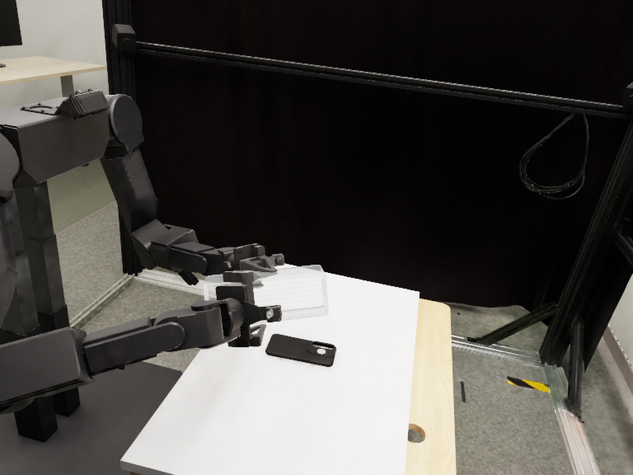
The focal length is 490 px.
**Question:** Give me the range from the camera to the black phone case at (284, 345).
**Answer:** Its depth is about 1.19 m.

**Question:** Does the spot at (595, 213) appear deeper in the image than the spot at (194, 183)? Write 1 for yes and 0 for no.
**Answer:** 0

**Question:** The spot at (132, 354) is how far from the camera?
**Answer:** That's 0.77 m.

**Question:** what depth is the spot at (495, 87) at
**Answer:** 1.94 m or so.

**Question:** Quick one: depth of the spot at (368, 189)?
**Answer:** Maybe 2.28 m.

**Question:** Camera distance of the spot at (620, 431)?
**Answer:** Its depth is about 1.91 m.

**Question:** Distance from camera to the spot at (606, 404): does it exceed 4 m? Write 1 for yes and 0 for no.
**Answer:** 0

